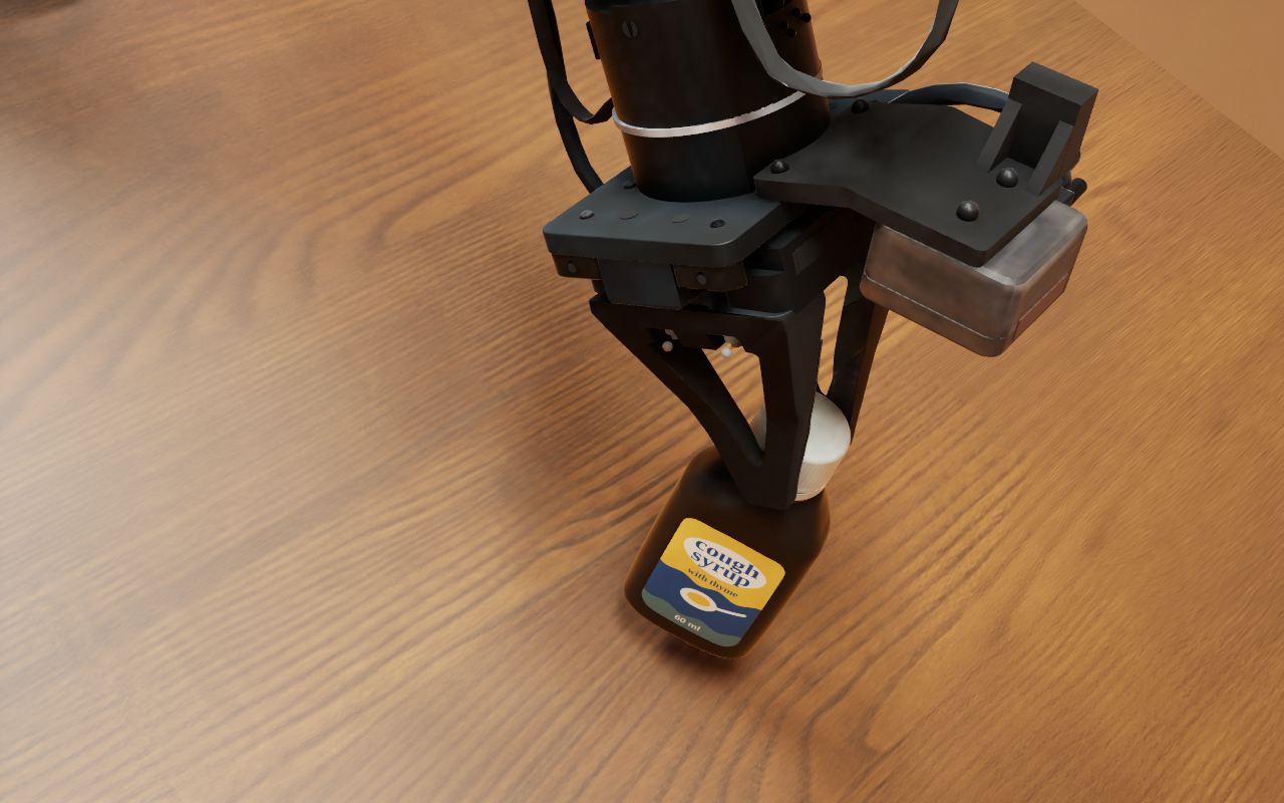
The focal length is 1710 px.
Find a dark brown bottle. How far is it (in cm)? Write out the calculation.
Pixel: (726, 545)
Edge pixels: (661, 510), (798, 586)
Span in pixels = sqrt((798 - 661)^2 + (586 - 510)^2) = 157 px
Actual span: about 5.0 cm
Depth = focal length * actual span / span in pixels = 1710 * 5.0 / 157 = 54.5 cm
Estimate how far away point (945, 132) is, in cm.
44.7
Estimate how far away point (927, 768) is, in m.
0.610
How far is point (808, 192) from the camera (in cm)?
43.4
